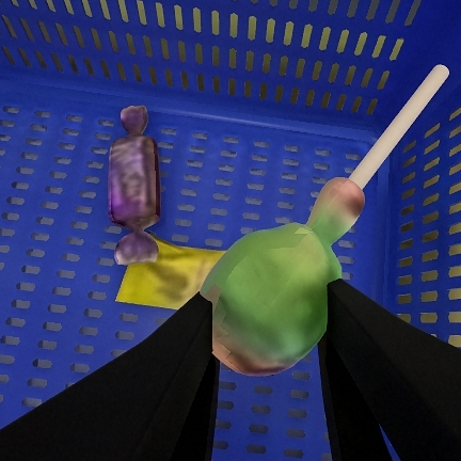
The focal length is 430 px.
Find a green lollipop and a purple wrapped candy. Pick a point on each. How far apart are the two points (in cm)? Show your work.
Green lollipop: at (280, 330), depth ≈ 7.7 cm
Purple wrapped candy: at (127, 168), depth ≈ 19.8 cm
Offset in the image plane ≈ 7.5 cm
Depth offset = 19.8 - 7.7 = 12.1 cm
Total distance = √(offset in the image plane² + depth offset²) = √(7.5² + 12.1²) = 14.2 cm
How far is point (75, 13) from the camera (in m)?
0.182
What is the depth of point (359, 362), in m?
0.061
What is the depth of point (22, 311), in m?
0.192
